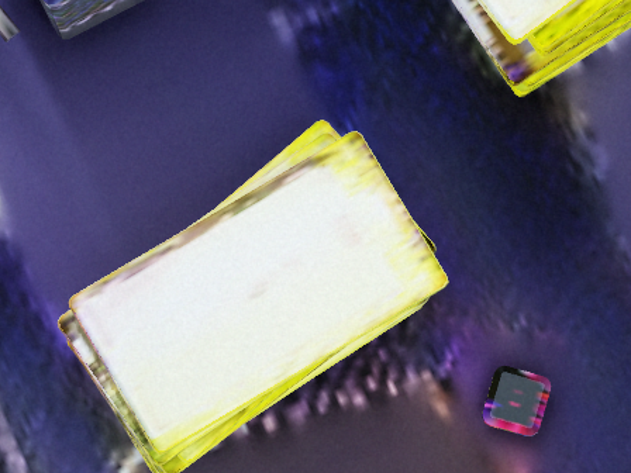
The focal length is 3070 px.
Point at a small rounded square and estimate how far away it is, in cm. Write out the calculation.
Pixel: (507, 411)
Edge pixels: (508, 430), (525, 371)
Size in the image = sqrt((525 - 508)**2 + (430 - 371)**2) = 61 px
Actual size ~ 2.1 cm
Depth = focal length * actual size / size in the image = 3070 * 2.1 / 61 = 105.7 cm
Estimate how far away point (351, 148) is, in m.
1.008
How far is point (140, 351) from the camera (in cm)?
100.4
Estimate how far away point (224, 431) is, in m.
1.026
